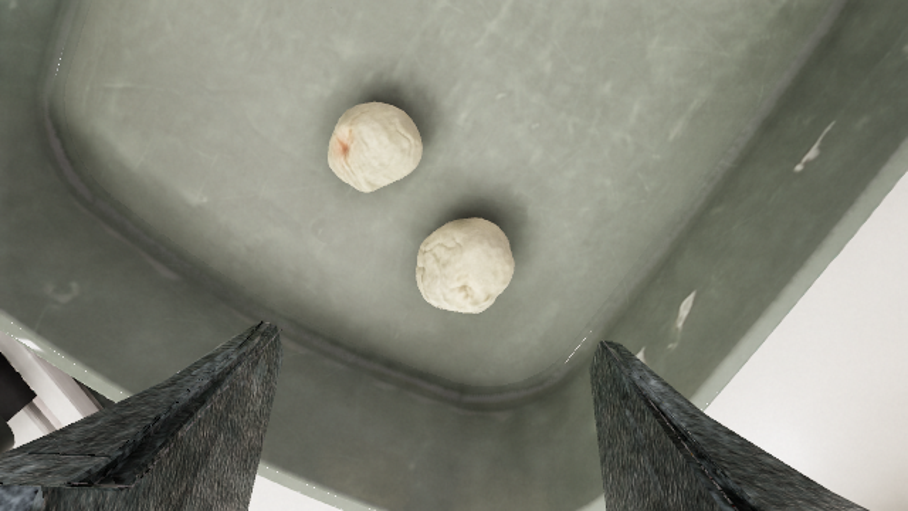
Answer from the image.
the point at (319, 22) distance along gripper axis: 13.8 cm
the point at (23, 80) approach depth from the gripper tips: 11.9 cm
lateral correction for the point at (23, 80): Left by 14.7 cm
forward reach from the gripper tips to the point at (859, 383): 6.8 cm
